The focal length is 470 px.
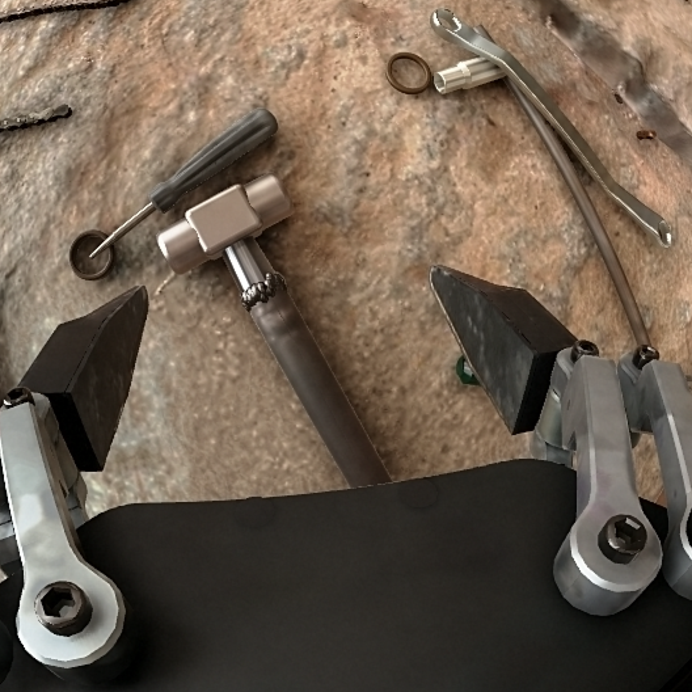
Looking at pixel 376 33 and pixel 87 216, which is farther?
pixel 376 33

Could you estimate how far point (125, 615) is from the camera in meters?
0.03

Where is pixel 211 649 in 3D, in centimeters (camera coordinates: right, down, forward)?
(-1.2, 2.9, 3.7)

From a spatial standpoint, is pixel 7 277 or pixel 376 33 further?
pixel 376 33

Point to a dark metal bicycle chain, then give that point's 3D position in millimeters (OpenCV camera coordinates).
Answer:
[47,115], at (-194, -149, 235)

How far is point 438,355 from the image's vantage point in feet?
0.99

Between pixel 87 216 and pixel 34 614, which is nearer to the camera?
pixel 34 614

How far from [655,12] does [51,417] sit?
18.76 inches

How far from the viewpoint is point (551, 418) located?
0.08 m

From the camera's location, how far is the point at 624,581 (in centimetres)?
3.5

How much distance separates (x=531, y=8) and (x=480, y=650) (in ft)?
1.37

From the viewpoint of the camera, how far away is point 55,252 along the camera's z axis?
0.831ft

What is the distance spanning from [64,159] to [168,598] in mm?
304

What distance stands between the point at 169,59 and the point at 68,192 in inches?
4.49

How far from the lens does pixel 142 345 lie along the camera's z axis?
0.27m

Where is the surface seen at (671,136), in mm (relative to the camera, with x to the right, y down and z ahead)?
(293, -169, 313)

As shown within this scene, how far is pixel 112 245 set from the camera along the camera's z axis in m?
0.25

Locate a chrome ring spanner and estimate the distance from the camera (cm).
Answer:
(625, 202), 31.2 cm

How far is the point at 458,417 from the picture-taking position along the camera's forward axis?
0.31 m
